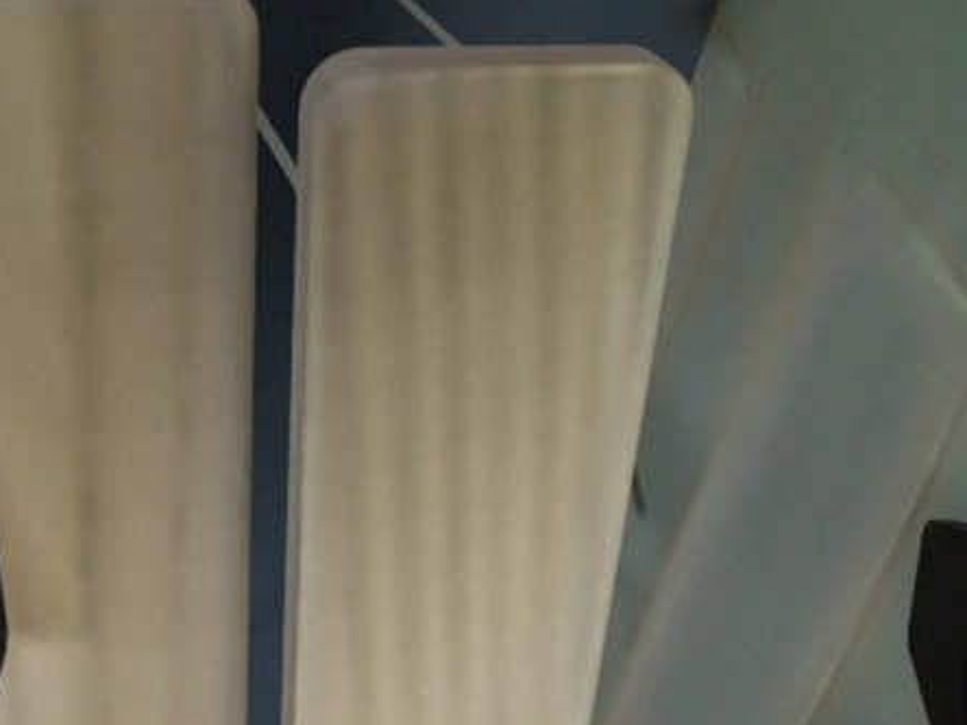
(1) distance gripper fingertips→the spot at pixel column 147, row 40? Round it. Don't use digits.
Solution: twelve centimetres
